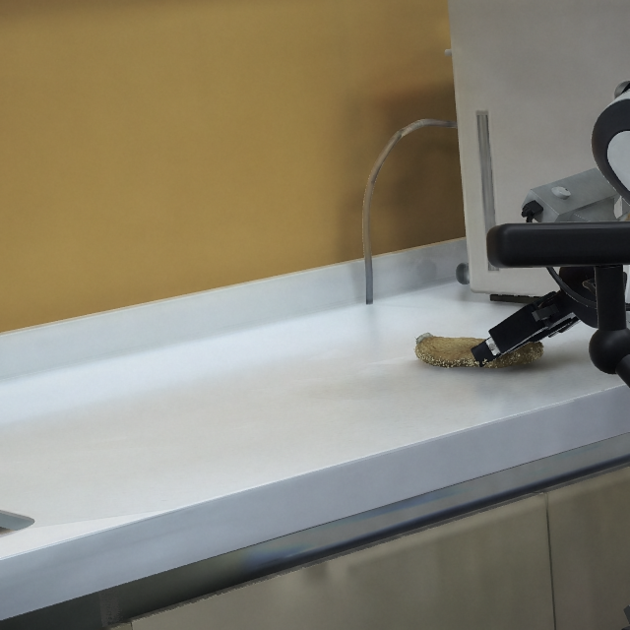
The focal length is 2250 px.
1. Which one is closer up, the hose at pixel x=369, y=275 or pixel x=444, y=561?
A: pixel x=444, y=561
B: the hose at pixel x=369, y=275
A
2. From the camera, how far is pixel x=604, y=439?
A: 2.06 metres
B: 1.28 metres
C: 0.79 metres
A
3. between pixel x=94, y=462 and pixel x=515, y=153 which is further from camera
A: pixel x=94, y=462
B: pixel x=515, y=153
B
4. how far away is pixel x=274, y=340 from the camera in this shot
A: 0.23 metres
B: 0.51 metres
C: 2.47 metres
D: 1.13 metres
C
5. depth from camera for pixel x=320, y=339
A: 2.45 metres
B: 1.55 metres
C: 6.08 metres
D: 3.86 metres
A
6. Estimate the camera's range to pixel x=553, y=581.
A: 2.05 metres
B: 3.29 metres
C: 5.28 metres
A
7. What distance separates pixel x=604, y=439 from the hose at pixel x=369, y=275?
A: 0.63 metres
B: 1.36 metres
A
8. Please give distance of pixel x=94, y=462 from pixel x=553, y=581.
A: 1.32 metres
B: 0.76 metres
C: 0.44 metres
C
